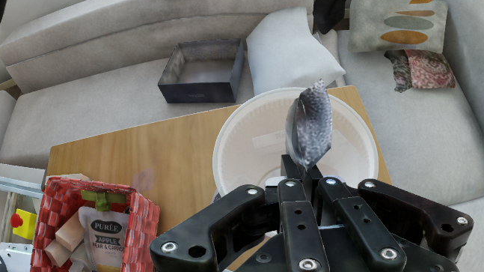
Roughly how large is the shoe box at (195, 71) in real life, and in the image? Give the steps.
True size ≈ 33.7 cm
Edges: (163, 72), (243, 70)
Size in pixels = sqrt((243 - 163)^2 + (72 - 70)^2) = 80 px
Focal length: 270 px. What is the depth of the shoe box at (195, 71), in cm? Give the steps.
Distance from the camera = focal length * true size / size in pixels = 270 * 33.7 / 80 = 113.7 cm
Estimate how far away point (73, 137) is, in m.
1.049
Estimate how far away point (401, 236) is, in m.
0.106
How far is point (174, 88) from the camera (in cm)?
102.6
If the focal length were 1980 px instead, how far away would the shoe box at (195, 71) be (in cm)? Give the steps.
Distance from the camera = focal length * true size / size in pixels = 1980 * 33.7 / 80 = 834.1 cm
